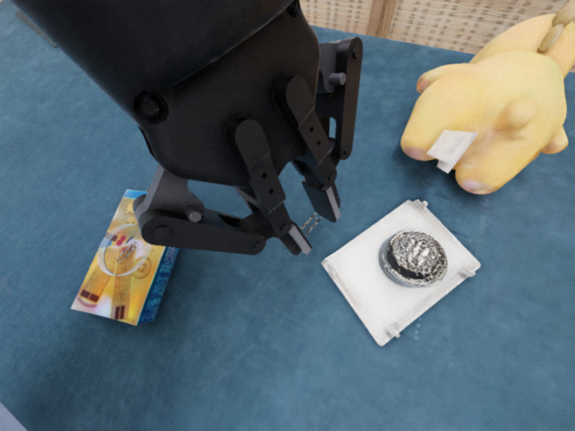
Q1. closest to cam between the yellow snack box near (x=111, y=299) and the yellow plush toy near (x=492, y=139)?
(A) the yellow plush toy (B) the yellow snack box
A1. A

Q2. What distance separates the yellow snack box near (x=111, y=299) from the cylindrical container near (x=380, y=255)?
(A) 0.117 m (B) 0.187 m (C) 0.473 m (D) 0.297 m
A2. D

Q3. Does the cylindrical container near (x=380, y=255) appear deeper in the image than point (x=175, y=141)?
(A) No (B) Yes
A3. B

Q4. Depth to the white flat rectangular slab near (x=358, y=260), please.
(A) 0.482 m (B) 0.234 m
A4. B

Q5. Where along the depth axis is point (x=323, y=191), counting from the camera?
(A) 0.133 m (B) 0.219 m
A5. A

